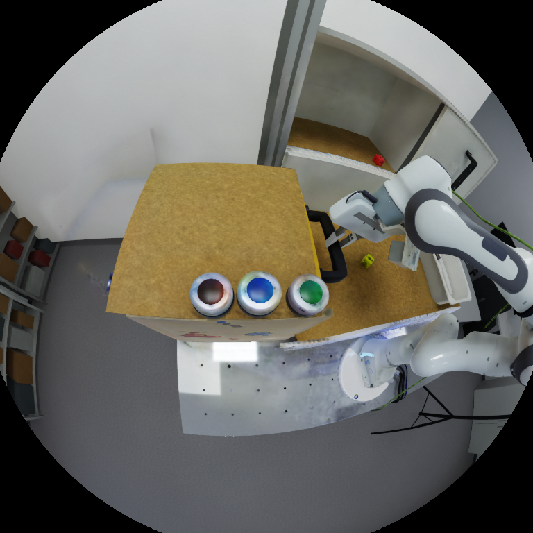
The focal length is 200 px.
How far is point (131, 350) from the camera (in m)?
1.237
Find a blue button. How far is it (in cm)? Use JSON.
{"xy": [246, 302], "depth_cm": 28.9}
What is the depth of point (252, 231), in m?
0.393
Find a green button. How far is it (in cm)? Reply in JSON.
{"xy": [305, 311], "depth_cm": 30.1}
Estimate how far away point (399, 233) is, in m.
0.351
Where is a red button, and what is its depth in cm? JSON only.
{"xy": [227, 300], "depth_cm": 28.7}
